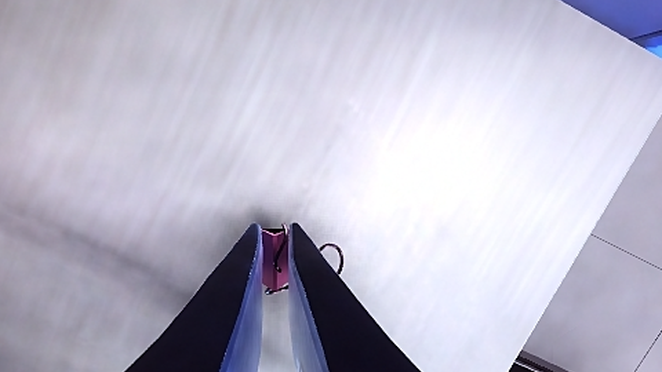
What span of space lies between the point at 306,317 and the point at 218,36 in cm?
7.8

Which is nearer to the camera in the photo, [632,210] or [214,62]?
[214,62]

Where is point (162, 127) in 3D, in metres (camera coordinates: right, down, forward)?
(-0.050, -0.017, 0.091)

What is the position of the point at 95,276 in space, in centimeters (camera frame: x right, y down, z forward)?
(-7.2, 2.7, 9.2)

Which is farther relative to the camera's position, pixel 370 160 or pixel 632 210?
pixel 632 210

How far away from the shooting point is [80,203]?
88 millimetres

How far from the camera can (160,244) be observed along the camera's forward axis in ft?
0.312

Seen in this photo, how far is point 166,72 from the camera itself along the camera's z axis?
8.9 cm

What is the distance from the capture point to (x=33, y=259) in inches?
3.45

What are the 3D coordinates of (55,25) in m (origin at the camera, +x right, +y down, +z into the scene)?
(-0.075, -0.044, 0.081)

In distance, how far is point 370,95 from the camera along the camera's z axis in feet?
0.336

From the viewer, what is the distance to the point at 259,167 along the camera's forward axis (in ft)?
0.323

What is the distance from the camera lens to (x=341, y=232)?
106 millimetres

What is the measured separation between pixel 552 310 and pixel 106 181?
4.000 feet

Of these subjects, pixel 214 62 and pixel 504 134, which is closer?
pixel 214 62

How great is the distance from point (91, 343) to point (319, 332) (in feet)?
0.288

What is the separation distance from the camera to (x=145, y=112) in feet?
0.293

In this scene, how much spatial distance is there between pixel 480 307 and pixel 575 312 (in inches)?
46.18

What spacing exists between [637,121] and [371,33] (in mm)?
87

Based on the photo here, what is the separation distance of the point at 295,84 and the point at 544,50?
7.3 cm

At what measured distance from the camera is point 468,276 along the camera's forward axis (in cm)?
11.7
